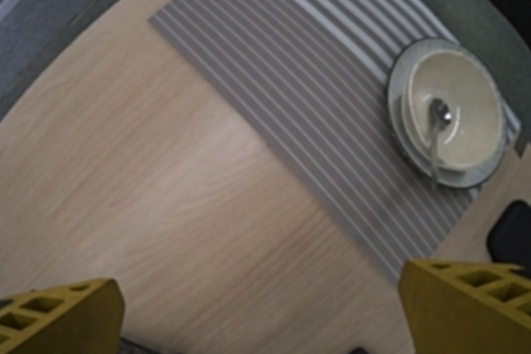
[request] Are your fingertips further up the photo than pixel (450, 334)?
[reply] yep
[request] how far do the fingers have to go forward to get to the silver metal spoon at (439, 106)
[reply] approximately 0.229 m
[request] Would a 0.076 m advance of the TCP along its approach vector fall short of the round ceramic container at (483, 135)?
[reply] yep
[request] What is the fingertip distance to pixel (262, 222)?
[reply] approximately 0.226 m
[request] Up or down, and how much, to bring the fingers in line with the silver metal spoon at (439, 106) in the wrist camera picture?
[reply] up 0.024 m
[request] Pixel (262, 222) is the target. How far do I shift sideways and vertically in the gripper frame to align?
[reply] right 0.013 m, down 0.101 m
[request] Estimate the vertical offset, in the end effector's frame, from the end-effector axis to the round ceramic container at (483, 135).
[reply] up 0.004 m
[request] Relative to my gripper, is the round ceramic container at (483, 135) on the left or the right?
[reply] right
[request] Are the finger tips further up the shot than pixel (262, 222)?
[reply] nope
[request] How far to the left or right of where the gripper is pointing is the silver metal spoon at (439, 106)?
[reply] right 0.214 m
